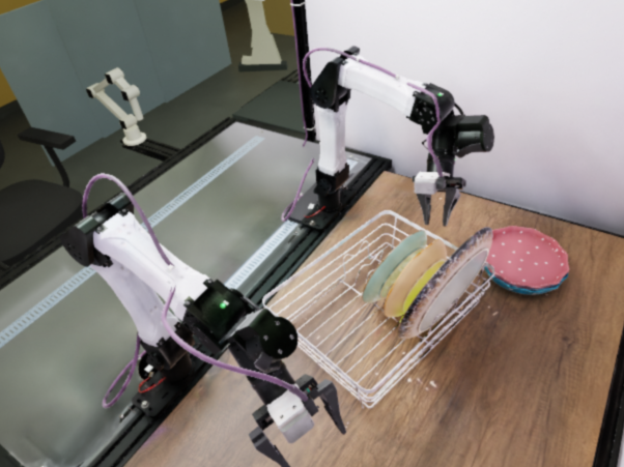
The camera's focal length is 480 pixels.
The pink polka dot plate at column 547, row 262 has a depth from the camera of 112.6 cm.
The white wire dish rack at column 352, row 384 appears at a camera distance of 87.0 cm.
Comparing point column 263, row 387 and the blue polka dot plate at column 517, row 290, the more distant object is the blue polka dot plate at column 517, row 290.
Depth-wise, of the large speckled beige plate at column 466, row 256 and point column 29, row 183, the nearer is the large speckled beige plate at column 466, row 256.
In this image, the depth of point column 340, row 420 is roughly 71.4 cm.
